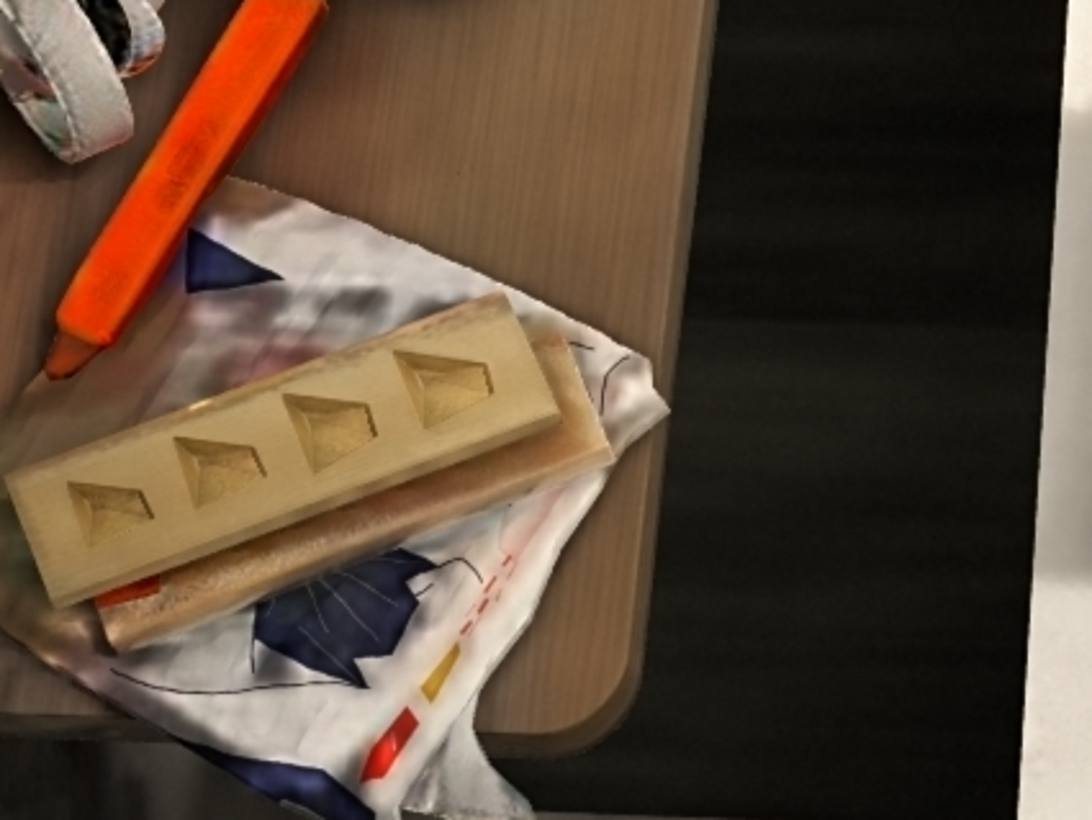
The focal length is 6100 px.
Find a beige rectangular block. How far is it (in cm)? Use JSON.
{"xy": [247, 533], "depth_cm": 238.7}
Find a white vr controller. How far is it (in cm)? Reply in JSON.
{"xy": [44, 42], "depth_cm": 243.2}
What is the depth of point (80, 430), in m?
2.44
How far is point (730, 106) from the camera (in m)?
3.29
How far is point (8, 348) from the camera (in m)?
2.47
